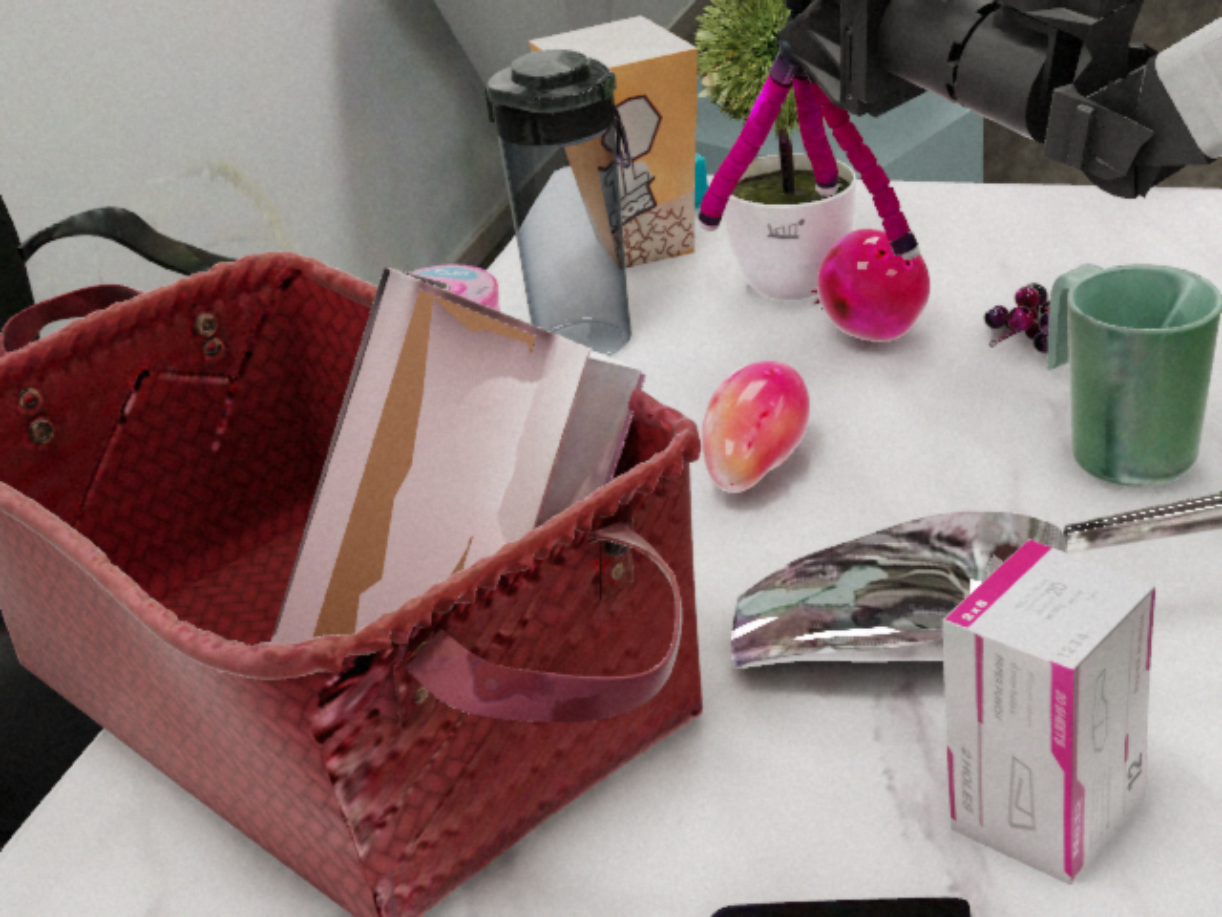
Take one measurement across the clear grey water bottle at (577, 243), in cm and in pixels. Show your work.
Actual span ≈ 7.3 cm
Edges: (517, 249), (622, 240)
Span in the image = sqrt((622 - 517)^2 + (249 - 240)^2) = 105 px
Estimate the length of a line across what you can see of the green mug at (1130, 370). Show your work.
Actual span ≈ 13.5 cm
Edges: (1122, 485), (1139, 263)
Span in the image = sqrt((1139 - 1122)^2 + (485 - 263)^2) = 223 px
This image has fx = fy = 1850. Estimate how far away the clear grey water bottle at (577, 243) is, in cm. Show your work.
Depth = focal length * actual span / span in the image = 1850 * 7.3 / 105 = 128.6 cm
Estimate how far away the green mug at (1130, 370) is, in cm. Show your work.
Depth = focal length * actual span / span in the image = 1850 * 13.5 / 223 = 112.0 cm
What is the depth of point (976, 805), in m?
0.859
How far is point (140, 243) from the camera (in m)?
1.781
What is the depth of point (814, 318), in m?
1.339
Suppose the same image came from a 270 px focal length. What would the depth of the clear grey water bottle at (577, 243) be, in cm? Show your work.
Depth = focal length * actual span / span in the image = 270 * 7.3 / 105 = 18.8 cm
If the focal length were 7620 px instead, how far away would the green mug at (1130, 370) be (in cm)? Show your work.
Depth = focal length * actual span / span in the image = 7620 * 13.5 / 223 = 461.3 cm
